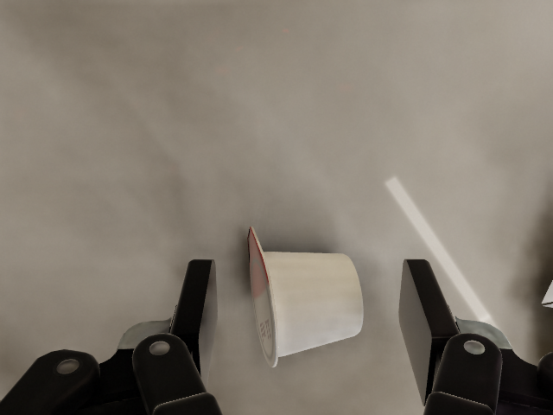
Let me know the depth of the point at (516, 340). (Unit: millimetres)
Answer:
221mm
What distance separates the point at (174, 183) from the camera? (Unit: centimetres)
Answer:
19.4cm
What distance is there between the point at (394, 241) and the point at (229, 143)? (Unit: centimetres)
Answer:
6.1cm
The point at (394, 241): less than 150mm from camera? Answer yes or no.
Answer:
No
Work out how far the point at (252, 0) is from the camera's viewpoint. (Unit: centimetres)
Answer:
17.2cm
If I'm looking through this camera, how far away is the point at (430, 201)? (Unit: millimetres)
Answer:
198mm
